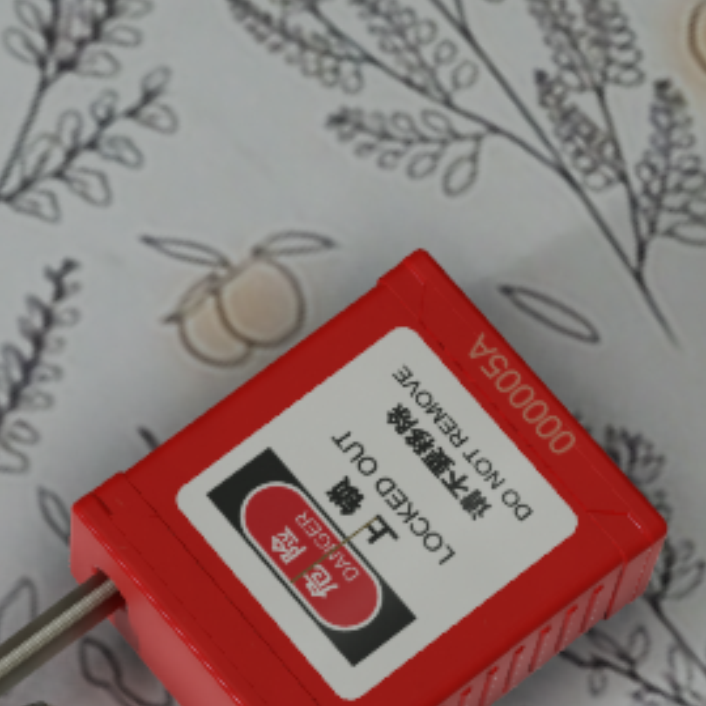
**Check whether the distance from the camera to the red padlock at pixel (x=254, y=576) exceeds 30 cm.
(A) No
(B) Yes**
B

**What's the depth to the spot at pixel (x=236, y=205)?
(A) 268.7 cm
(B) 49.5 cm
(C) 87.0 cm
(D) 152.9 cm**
B

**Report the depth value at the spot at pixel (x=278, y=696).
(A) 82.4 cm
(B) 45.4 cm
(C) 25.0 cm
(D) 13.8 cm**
B

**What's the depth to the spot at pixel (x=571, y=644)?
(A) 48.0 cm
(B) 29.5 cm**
A

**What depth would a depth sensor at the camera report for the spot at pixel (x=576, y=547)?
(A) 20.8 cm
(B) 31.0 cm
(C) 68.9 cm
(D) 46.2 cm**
D

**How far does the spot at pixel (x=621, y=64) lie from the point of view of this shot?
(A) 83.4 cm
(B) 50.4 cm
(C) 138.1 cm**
B

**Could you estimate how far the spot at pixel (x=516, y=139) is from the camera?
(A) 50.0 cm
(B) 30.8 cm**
A

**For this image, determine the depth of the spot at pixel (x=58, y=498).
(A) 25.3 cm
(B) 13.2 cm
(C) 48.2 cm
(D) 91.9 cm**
C

